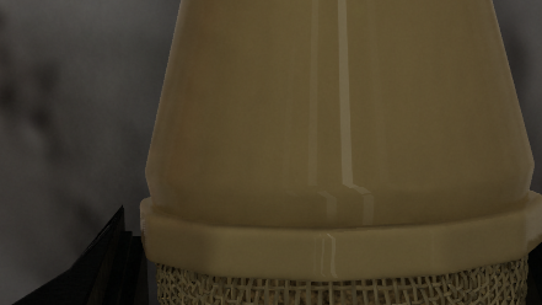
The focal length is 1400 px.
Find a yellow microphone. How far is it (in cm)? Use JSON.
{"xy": [315, 242], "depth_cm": 15.3}
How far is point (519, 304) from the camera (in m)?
0.171
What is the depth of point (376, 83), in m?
0.156
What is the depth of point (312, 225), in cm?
15.5
